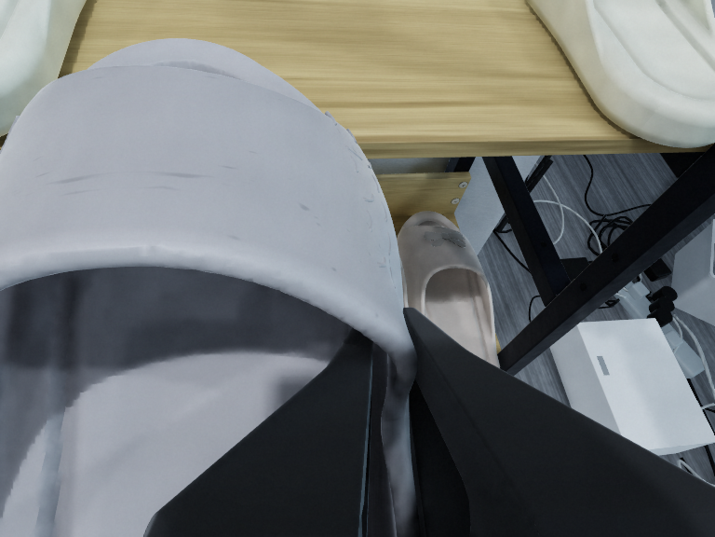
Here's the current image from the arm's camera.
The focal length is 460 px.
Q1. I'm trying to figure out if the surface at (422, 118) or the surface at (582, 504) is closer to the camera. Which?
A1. the surface at (582, 504)

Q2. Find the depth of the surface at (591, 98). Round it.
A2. 0.28 meters

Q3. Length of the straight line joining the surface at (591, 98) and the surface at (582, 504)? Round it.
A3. 0.30 meters

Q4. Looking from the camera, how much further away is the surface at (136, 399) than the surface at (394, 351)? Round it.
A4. 0.03 meters

